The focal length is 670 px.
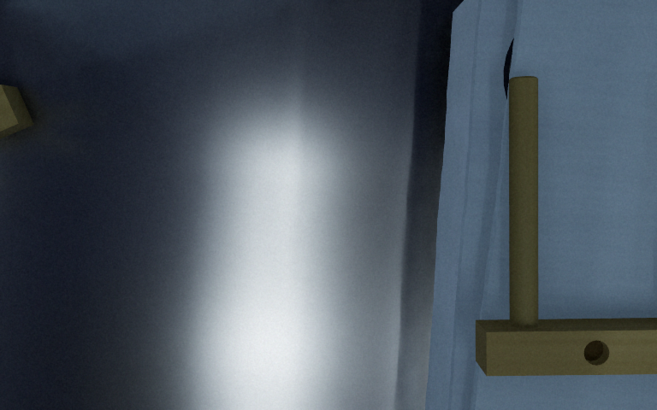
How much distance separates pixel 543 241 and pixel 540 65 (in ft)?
0.20

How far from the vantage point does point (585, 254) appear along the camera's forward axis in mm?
233

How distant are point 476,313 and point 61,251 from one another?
0.19 metres

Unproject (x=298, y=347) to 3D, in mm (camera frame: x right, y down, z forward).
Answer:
(-14, 65, 308)

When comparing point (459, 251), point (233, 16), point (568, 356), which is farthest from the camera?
point (233, 16)

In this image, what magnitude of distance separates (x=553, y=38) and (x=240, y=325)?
180 millimetres

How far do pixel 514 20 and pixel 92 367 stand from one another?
23.5 centimetres

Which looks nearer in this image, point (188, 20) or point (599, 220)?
point (599, 220)

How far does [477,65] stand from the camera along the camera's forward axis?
0.24 meters

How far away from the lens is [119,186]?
0.994 feet

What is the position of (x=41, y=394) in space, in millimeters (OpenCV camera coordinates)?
(-133, 88, 312)

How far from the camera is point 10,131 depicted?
0.965 ft

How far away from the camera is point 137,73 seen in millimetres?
298

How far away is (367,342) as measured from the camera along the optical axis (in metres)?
0.31

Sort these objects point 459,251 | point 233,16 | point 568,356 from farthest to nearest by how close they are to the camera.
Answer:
point 233,16, point 459,251, point 568,356

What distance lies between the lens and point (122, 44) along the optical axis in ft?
0.97

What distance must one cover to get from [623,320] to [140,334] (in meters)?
0.20

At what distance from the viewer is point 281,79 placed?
297 mm

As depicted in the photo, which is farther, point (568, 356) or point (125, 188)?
point (125, 188)

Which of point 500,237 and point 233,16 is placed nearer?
point 500,237

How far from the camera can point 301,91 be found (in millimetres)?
298

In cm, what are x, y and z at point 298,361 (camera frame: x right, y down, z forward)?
(-1.4, 7.2, 30.9)

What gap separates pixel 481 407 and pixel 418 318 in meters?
0.07
